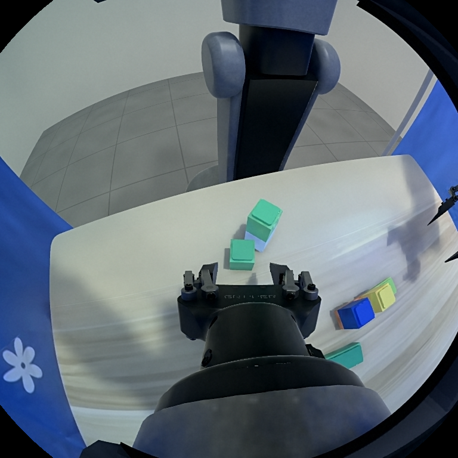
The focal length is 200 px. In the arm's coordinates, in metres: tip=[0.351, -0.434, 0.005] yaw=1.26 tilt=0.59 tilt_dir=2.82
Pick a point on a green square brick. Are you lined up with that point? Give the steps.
Green square brick: at (241, 253)
Where the gripper would land: (241, 273)
Error right in the picture ≈ -0.002 m
Error up in the picture ≈ 0.015 m
Picture right, in the arm's axes = (cos(yaw), sin(yaw)) = (cos(1.26), sin(1.26)) = (0.306, 0.952)
Picture up, in the arm's axes = (-sin(yaw), cos(yaw)) = (-0.952, 0.306)
Move = error right · picture right + error up · picture up = -0.002 · (0.306, 0.952) + 0.015 · (-0.952, 0.306) = (-0.015, 0.003) m
Target = tip + move = (0.351, -0.434) + (-0.015, 0.003) = (0.336, -0.431) m
Length of the move = √((-0.015)² + 0.003²) = 0.015 m
Lined up (within 0.02 m)? 0.015 < 0.02, so yes
